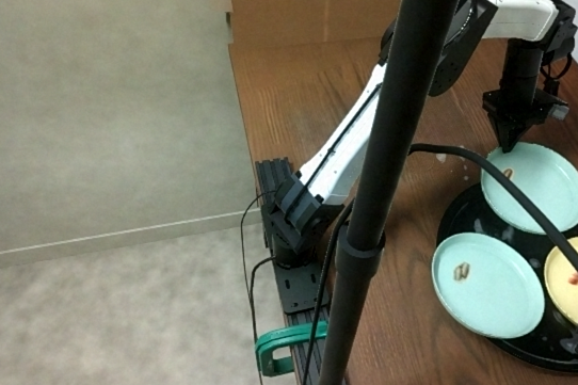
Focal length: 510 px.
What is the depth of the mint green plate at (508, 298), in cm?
76.1
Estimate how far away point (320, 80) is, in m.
1.10
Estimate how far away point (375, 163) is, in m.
0.25
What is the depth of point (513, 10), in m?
0.65
